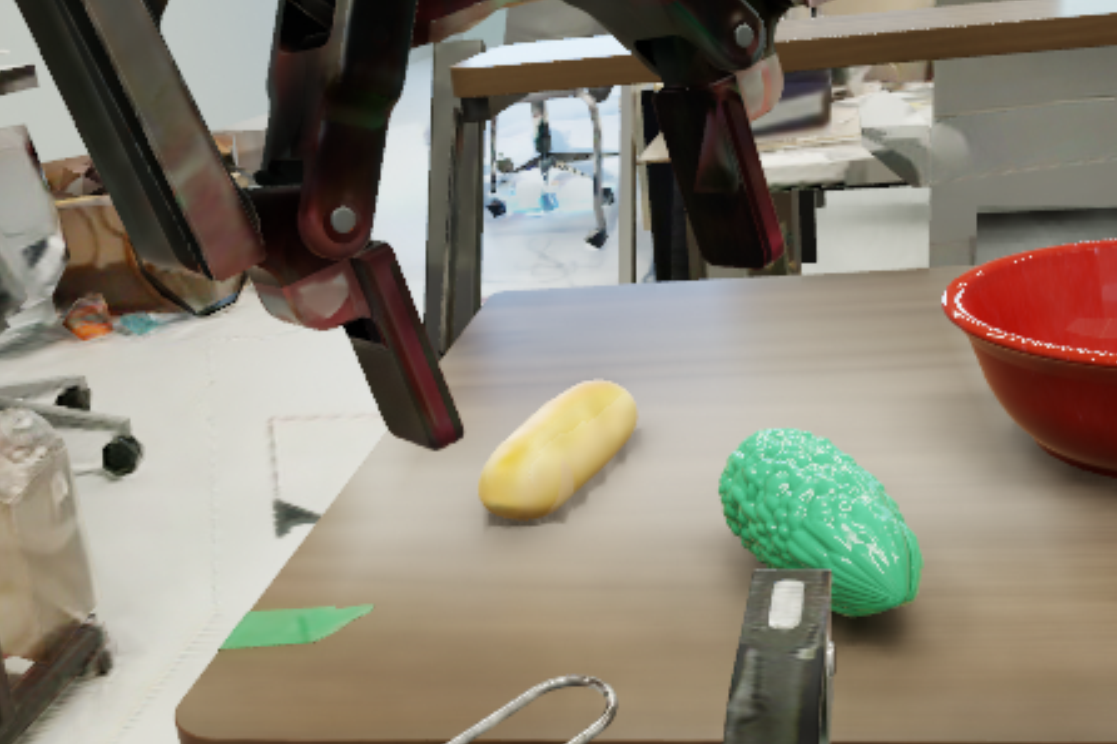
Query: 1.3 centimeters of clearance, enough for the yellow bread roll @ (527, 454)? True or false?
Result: False
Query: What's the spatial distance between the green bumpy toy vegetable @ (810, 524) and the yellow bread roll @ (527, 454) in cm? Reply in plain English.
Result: Approximately 12.5 centimeters.
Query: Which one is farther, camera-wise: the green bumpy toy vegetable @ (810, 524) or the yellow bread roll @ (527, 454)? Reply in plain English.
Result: The yellow bread roll is deeper.
